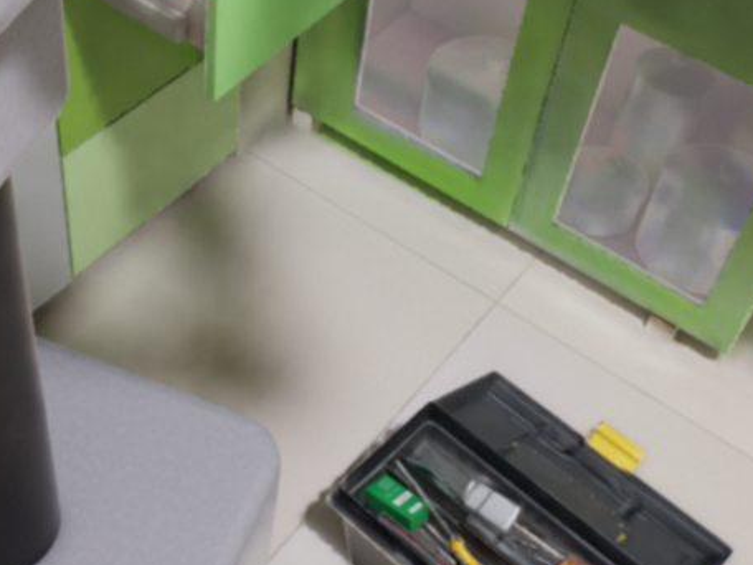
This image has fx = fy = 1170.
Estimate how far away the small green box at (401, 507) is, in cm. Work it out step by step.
Real span ≈ 7.6 cm
Opposite edges: (371, 485), (423, 523)
Apparent span = √((423 − 371)² + (523 − 485)²) = 64 px
Distance from the camera = focal length × real span ÷ apparent span = 1170 × 7.6 ÷ 64 = 138.9 cm
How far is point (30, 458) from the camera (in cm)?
104.3
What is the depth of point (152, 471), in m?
1.24
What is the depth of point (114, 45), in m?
1.51
